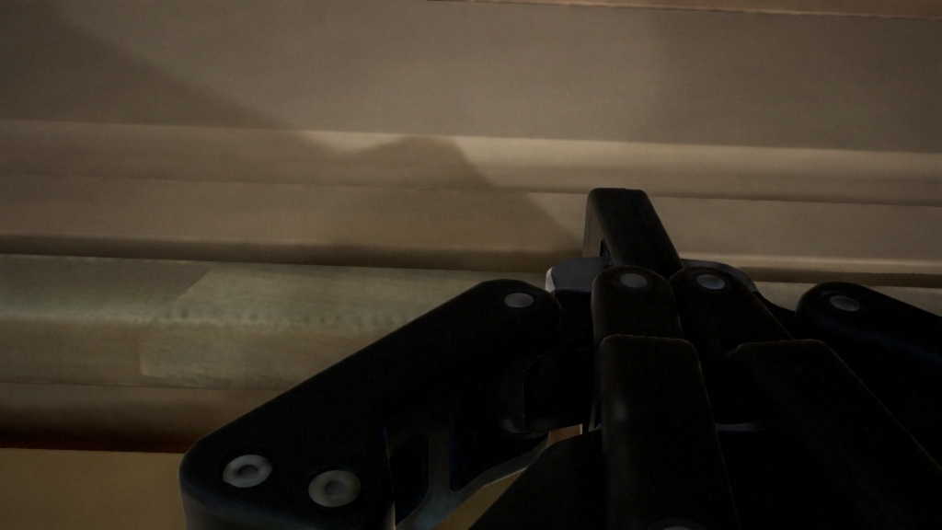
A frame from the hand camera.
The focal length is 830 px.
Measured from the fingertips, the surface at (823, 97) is 11.0 centimeters away.
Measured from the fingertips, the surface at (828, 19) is 16.5 centimeters away.
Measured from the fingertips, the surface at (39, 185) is 13.4 centimeters away.
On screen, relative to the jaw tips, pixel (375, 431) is lower.
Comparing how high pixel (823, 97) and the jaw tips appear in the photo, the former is higher.
